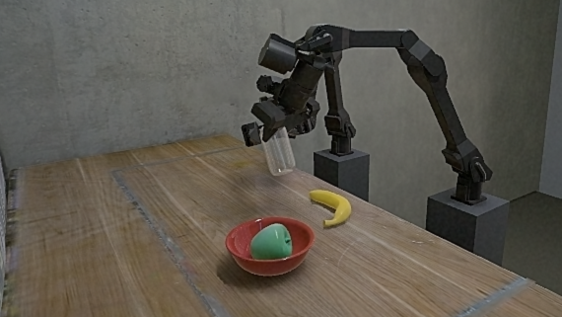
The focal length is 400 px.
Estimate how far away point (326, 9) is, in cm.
185.0
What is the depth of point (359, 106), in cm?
206.0
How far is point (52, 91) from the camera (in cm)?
132.9
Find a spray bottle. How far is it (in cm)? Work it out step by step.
Pixel: (278, 156)
Edges: (264, 153), (290, 145)
Size in the image = sqrt((290 - 264)**2 + (153 - 145)**2) = 27 px
True size ~ 6.1 cm
Depth = focal length * true size / size in the image = 400 * 6.1 / 27 = 90.4 cm
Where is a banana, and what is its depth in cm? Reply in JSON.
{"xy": [326, 196], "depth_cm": 97.2}
